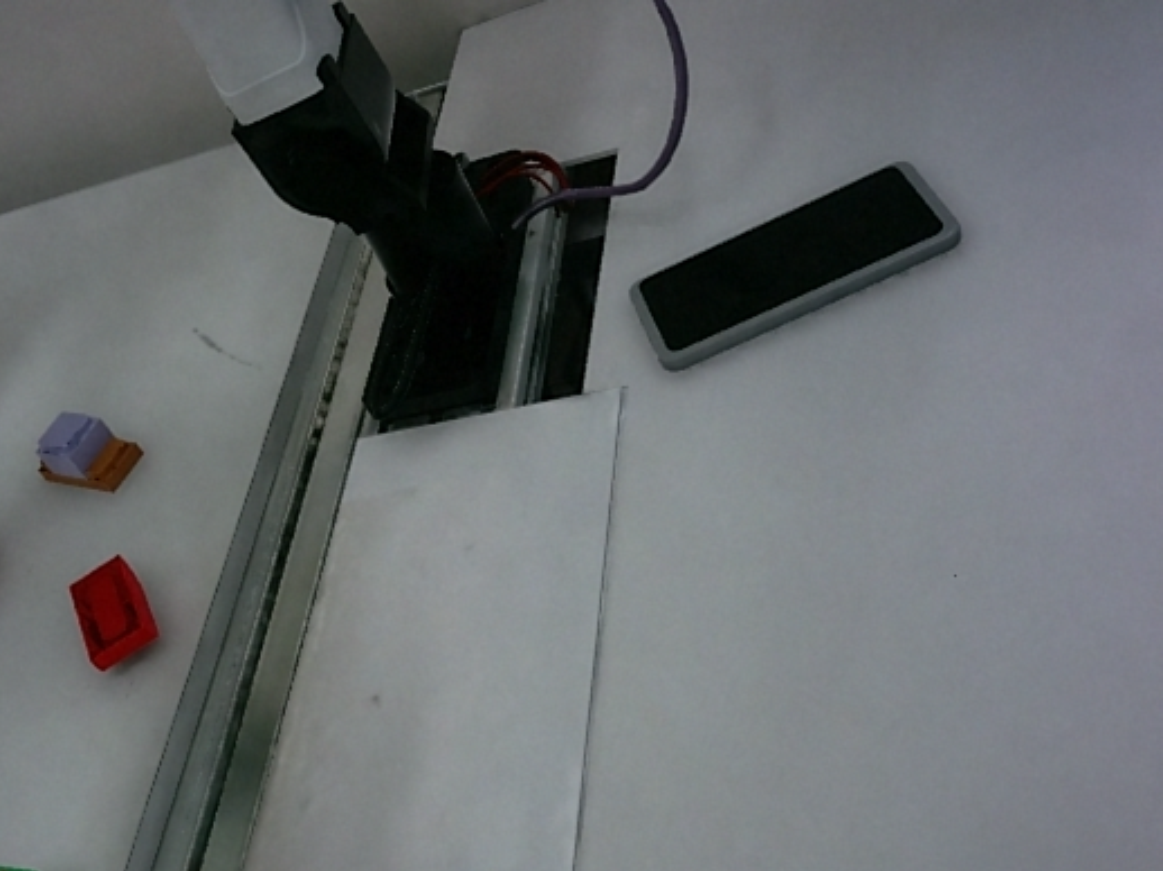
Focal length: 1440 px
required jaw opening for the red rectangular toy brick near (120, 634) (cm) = 3.6
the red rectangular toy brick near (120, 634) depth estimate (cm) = 71.4
